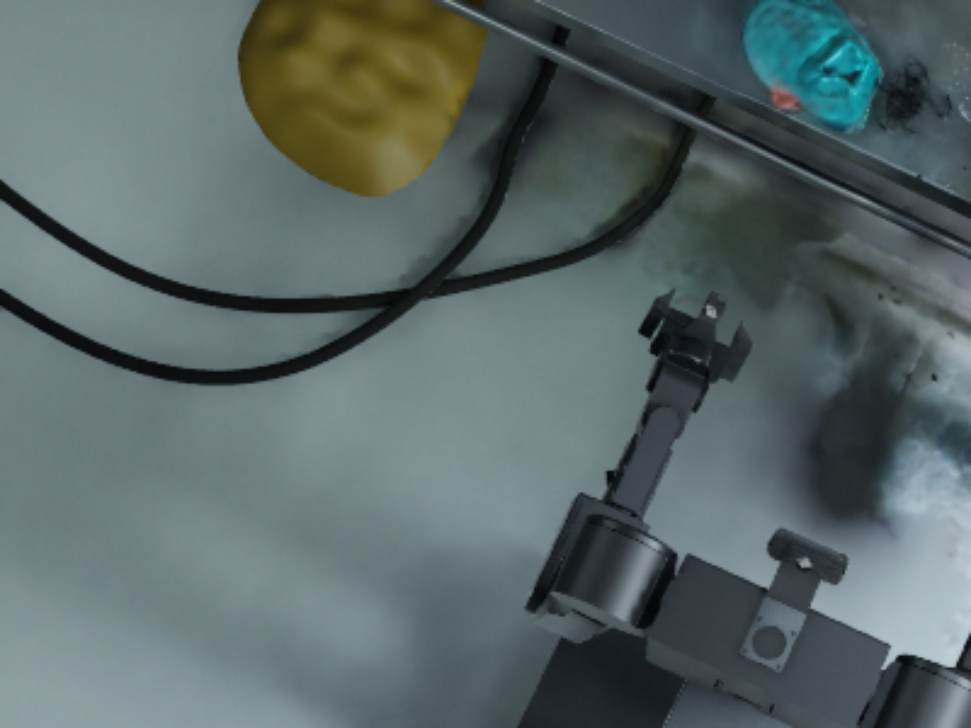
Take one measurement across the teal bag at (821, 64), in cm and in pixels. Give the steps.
Actual span ≈ 22.2 cm
Opposite edges: (745, 14), (871, 97)
Apparent span = √((871 - 745)² + (97 - 14)²) = 151 px
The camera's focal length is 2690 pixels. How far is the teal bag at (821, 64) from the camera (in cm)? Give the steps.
Distance = focal length · actual span / apparent span = 2690 · 22.2 / 151 = 395.5 cm
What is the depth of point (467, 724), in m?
4.093
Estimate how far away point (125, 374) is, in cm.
419.3
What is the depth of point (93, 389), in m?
4.183
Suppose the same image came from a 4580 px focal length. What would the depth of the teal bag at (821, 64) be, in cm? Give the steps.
Distance = focal length · actual span / apparent span = 4580 · 22.2 / 151 = 673.4 cm
